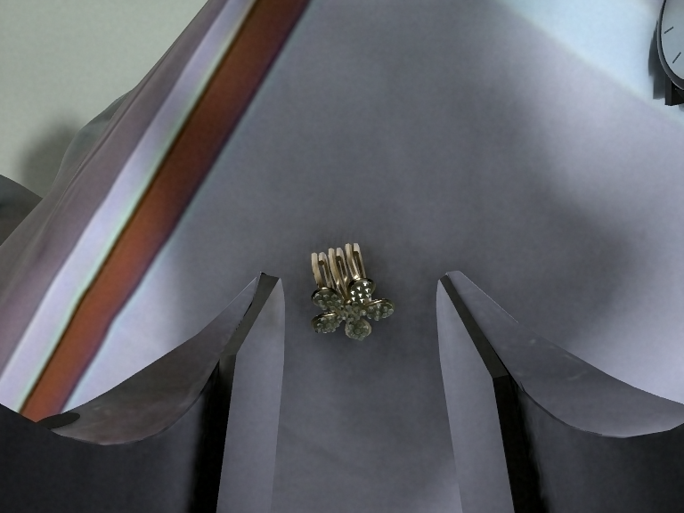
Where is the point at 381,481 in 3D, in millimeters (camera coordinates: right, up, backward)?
(11, -62, -191)

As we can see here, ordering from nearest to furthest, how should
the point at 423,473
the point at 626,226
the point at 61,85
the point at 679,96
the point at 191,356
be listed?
the point at 191,356, the point at 679,96, the point at 626,226, the point at 423,473, the point at 61,85

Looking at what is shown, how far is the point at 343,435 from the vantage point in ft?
0.603

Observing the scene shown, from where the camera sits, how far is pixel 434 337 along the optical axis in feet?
0.562

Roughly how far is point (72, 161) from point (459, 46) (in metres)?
0.200

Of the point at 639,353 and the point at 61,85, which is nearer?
the point at 639,353

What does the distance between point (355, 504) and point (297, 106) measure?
4.44 inches

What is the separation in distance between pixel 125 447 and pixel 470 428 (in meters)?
0.068

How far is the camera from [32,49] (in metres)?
0.560

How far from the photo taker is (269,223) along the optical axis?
158 millimetres

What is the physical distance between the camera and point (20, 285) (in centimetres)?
17.5

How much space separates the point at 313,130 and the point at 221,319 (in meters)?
0.051

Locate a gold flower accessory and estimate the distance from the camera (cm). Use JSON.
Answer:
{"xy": [347, 297], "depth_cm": 15.4}

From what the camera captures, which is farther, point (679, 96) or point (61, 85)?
point (61, 85)

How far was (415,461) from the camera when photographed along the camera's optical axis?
188 mm

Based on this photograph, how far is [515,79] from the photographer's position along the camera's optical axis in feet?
0.477

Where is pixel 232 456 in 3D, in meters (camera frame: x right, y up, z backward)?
(-0.015, -0.028, -0.095)

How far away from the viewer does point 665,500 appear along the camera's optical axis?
0.156 ft
